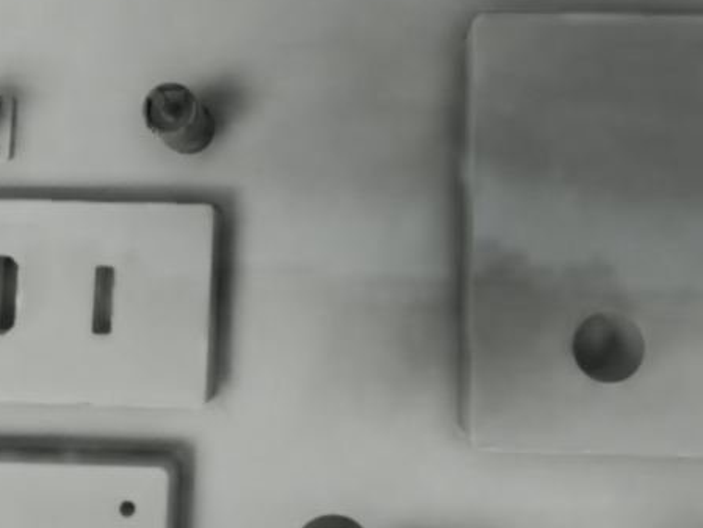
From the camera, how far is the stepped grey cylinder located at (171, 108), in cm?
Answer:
12 cm
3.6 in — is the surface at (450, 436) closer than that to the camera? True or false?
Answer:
false
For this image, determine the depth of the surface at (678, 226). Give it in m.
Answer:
0.12 m
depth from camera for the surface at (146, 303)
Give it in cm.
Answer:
13 cm
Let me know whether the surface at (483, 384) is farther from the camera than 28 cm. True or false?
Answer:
false
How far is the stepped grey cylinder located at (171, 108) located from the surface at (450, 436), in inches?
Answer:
4 in
